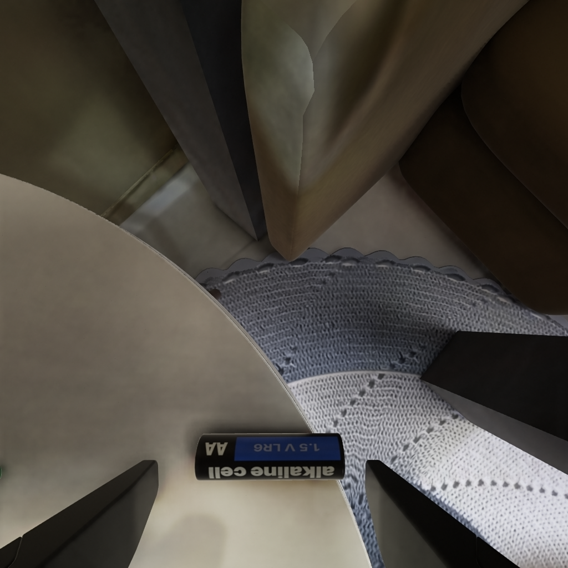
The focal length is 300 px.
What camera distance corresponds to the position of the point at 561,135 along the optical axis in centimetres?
38.3

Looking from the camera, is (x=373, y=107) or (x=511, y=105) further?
(x=511, y=105)

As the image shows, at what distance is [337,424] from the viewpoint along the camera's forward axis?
0.657 metres

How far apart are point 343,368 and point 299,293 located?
19.5 centimetres

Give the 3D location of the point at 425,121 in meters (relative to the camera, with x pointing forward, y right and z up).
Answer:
(0.545, 0.256, 0.293)

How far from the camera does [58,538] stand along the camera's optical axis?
0.058m

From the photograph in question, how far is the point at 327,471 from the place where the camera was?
9.7 centimetres

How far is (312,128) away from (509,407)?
448 mm

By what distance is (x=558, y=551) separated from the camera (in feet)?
2.057

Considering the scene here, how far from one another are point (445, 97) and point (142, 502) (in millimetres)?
644

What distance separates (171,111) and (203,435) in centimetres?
39.2

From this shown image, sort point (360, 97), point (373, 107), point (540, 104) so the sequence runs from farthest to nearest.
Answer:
point (540, 104)
point (373, 107)
point (360, 97)

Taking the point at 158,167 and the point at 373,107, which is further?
the point at 158,167

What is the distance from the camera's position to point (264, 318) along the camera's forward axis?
27.08 inches

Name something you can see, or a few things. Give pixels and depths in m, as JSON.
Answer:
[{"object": "black battery", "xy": [244, 466], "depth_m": 0.097}]

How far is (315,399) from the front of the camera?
66.5 cm

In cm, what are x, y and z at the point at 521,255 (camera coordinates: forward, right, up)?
(57.6, 45.4, 5.5)

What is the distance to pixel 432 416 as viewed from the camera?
0.663 meters
